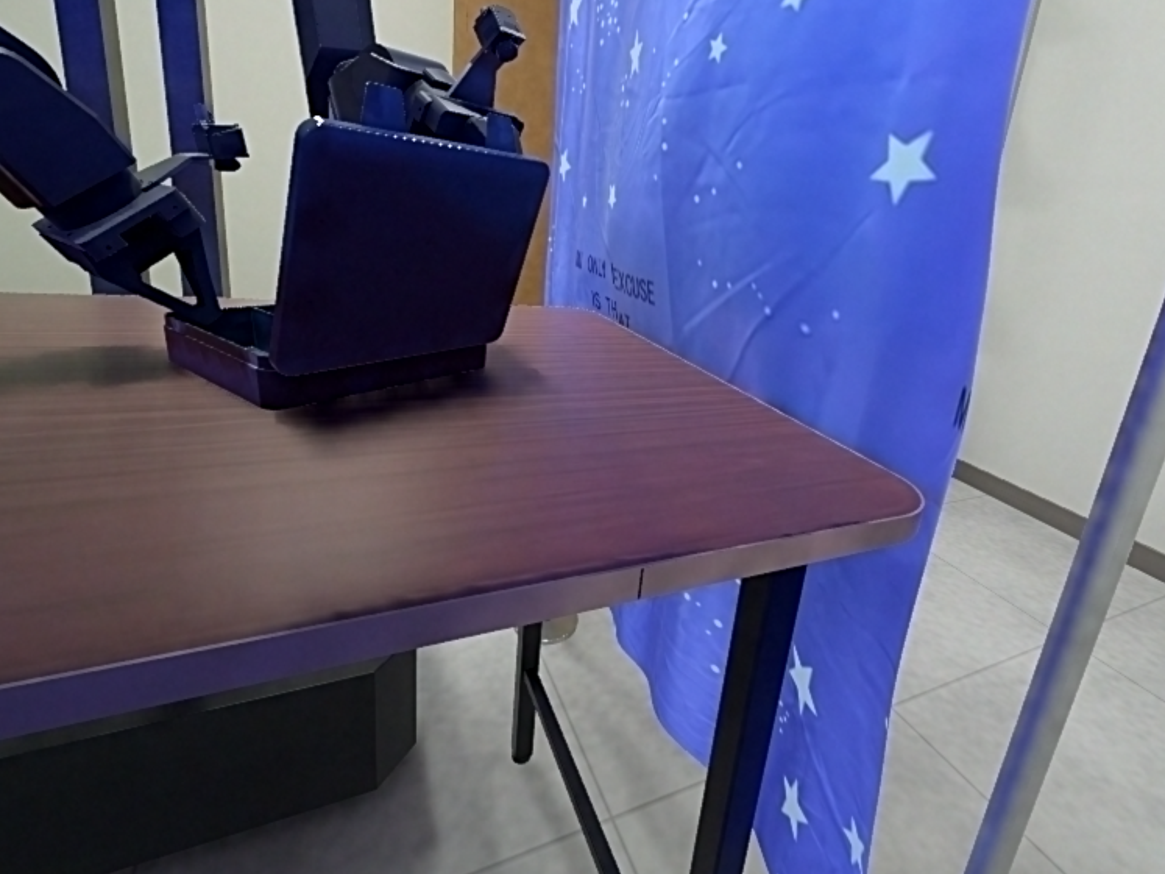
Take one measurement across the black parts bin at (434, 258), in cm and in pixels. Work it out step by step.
Real size ≈ 20.8 cm
Edge pixels: (274, 410), (463, 143)
Size in pixels = √((463 − 274)² + (410 − 143)²) = 327 px
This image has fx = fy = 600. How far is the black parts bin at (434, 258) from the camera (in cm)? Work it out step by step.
Distance = focal length × real size / size in pixels = 600 × 20.8 / 327 = 38.2 cm
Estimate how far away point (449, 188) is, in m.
0.392
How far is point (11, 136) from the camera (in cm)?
33.8
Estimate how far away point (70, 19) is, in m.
0.698
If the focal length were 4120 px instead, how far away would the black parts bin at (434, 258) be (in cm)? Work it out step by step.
Distance = focal length × real size / size in pixels = 4120 × 20.8 / 327 = 262.1 cm
